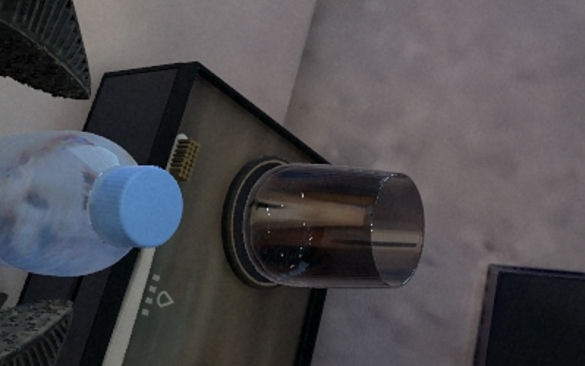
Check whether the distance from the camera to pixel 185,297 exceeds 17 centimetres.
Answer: Yes.
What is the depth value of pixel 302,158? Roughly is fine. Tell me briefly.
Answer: Roughly 47 centimetres.
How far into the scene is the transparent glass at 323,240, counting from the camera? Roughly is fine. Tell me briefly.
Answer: Maybe 37 centimetres.
